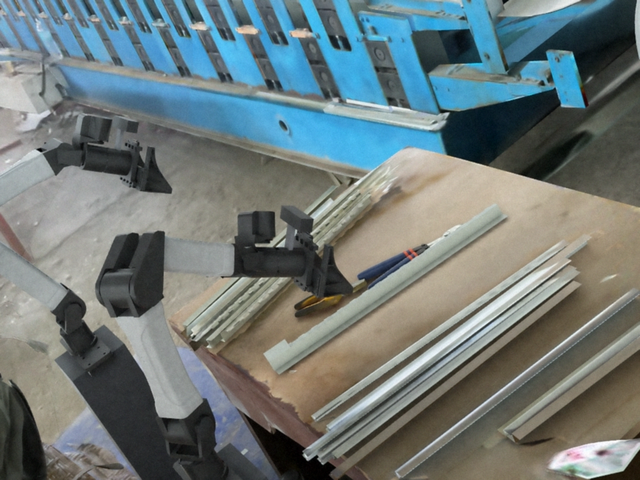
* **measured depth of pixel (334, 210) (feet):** 7.5
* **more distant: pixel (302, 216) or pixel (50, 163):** pixel (50, 163)
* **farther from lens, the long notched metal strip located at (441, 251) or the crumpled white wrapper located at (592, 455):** long notched metal strip
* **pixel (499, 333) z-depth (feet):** 5.5
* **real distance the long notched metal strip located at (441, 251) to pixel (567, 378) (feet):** 1.6
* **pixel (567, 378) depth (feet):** 5.1
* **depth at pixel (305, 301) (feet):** 6.7
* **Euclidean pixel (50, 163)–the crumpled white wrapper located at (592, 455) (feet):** 4.2
